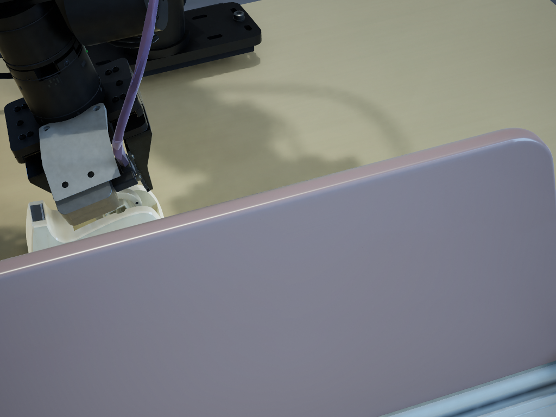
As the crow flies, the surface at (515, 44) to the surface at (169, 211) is 0.42 meters.
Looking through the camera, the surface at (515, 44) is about 1.59 meters away.
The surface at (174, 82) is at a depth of 1.54 meters.
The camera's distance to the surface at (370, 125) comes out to 1.48 meters.
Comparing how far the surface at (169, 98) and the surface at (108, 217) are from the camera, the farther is the surface at (169, 98).
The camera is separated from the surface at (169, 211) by 1.38 meters.
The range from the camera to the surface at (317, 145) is 1.46 meters.
